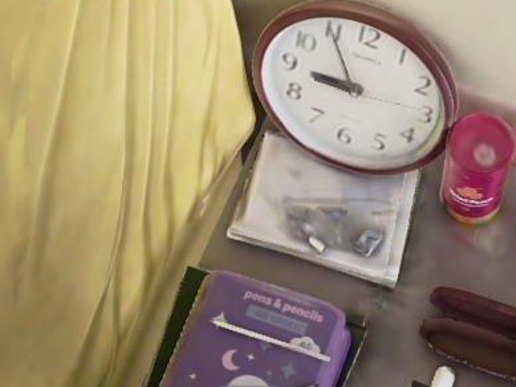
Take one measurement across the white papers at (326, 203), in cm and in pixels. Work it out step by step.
Actual span ~ 19.5 cm
Edge pixels: (248, 182), (395, 222)
Apparent span = sqrt((395 - 248)**2 + (222 - 182)**2) = 152 px
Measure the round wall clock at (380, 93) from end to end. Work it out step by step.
Actual span ~ 26.0 cm
Edge pixels: (254, 51), (456, 119)
Apparent span = sqrt((456 - 254)**2 + (119 - 51)**2) = 213 px
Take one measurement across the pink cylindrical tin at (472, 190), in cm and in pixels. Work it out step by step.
Actual span ~ 7.9 cm
Edge pixels: (441, 185), (502, 196)
Apparent span = sqrt((502 - 441)**2 + (196 - 185)**2) = 62 px
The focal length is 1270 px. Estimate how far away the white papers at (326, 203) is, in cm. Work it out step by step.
Depth = focal length * actual span / apparent span = 1270 * 19.5 / 152 = 162.9 cm
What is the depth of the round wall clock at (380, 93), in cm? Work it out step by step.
Depth = focal length * actual span / apparent span = 1270 * 26.0 / 213 = 155.0 cm
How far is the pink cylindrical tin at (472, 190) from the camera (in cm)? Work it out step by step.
Depth = focal length * actual span / apparent span = 1270 * 7.9 / 62 = 161.8 cm
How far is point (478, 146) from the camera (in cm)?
152.2
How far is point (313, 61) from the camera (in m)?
1.548
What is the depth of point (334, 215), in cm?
160.1
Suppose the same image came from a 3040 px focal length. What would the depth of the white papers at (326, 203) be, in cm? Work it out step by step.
Depth = focal length * actual span / apparent span = 3040 * 19.5 / 152 = 390.0 cm
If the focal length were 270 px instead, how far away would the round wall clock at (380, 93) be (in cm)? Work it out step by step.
Depth = focal length * actual span / apparent span = 270 * 26.0 / 213 = 33.0 cm
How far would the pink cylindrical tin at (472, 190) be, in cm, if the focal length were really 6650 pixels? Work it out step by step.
Depth = focal length * actual span / apparent span = 6650 * 7.9 / 62 = 847.3 cm
